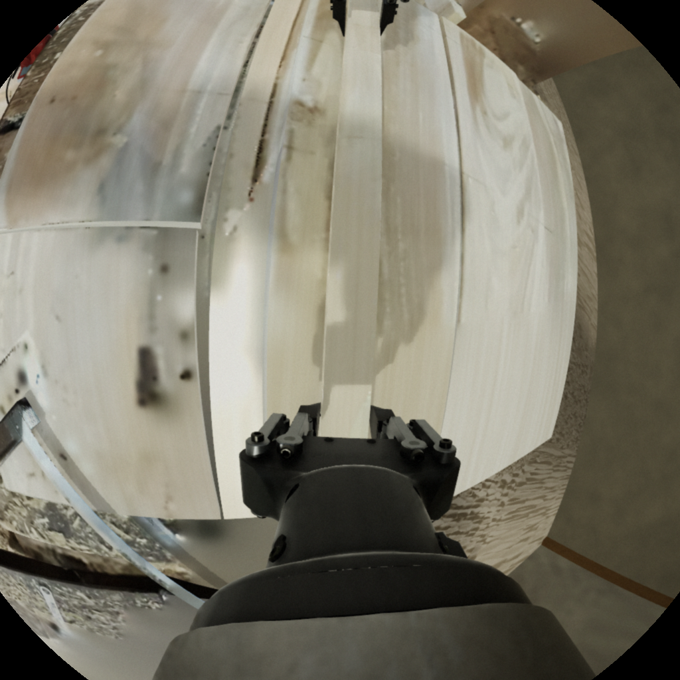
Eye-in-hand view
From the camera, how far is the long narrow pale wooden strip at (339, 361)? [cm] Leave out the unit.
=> 20.3
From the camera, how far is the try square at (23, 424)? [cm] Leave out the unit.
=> 13.7
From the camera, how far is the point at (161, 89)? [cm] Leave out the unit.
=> 16.9
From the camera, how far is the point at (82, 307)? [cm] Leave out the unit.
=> 17.4
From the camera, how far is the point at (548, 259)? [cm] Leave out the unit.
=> 40.3
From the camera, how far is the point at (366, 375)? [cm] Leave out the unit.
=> 20.5
